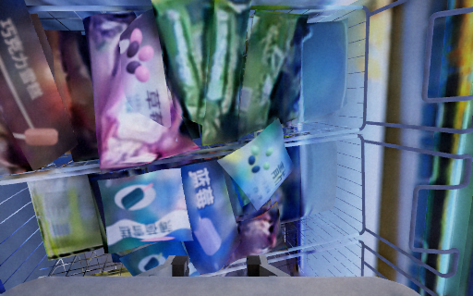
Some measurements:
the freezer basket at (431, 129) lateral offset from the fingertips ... right: 25.0 cm
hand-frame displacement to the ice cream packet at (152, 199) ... left: 8.3 cm, up: 2.9 cm, forward: 9.7 cm
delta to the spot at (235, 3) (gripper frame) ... right: 1.2 cm, up: 26.9 cm, forward: 11.2 cm
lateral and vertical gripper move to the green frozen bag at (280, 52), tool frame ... right: 7.3 cm, up: 21.9 cm
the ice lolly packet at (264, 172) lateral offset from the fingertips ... right: 5.1 cm
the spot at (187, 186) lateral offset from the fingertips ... left: 4.8 cm
